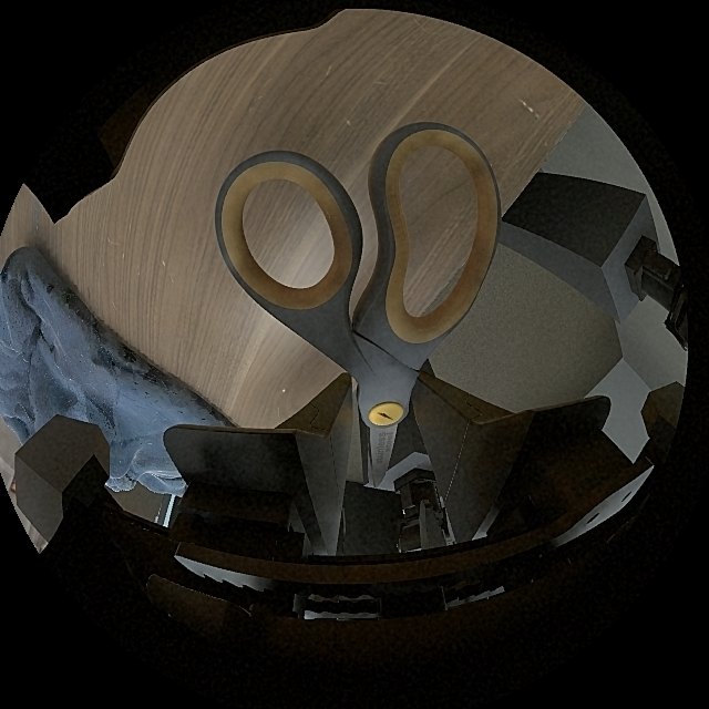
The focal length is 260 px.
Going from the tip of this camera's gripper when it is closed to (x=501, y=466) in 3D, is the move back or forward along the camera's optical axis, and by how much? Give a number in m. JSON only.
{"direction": "back", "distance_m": 0.067}

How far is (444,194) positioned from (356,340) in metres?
0.150

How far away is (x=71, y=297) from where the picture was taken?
0.158 metres

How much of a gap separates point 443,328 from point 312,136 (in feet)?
0.515

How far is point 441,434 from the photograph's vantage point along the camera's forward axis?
77 mm

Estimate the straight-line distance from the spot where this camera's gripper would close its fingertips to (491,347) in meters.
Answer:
1.469

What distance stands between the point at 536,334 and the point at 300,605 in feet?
5.617

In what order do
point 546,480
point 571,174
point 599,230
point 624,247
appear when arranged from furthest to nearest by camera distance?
1. point 571,174
2. point 599,230
3. point 624,247
4. point 546,480

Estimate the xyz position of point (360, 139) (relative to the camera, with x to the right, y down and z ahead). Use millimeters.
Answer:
(4, -146, 132)

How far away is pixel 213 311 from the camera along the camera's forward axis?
0.679 feet

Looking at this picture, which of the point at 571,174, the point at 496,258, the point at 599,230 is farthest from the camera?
the point at 496,258

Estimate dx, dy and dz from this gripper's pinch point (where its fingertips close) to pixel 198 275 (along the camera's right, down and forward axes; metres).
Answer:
(-0.142, -0.080, 0.072)

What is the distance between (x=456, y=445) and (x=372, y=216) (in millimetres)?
162

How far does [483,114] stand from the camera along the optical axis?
11.3cm

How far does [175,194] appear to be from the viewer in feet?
0.457

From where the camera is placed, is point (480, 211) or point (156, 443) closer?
point (480, 211)

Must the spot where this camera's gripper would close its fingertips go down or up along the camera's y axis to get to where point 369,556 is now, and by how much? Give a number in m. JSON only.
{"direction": "down", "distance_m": 0.026}

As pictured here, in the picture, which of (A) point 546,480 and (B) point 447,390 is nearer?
(A) point 546,480

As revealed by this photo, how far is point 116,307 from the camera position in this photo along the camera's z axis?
0.190 meters

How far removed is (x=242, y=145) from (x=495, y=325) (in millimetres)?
1418

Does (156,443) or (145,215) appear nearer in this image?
(145,215)

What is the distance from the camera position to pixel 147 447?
10.12 inches

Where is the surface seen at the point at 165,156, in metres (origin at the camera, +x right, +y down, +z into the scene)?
(-0.146, -0.153, 0.118)

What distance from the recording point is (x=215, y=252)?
0.174 metres

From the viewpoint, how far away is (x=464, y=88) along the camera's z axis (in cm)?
10.1

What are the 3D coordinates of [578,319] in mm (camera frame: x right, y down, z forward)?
(1494, -232, 1244)

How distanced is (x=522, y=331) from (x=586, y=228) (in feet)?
4.211
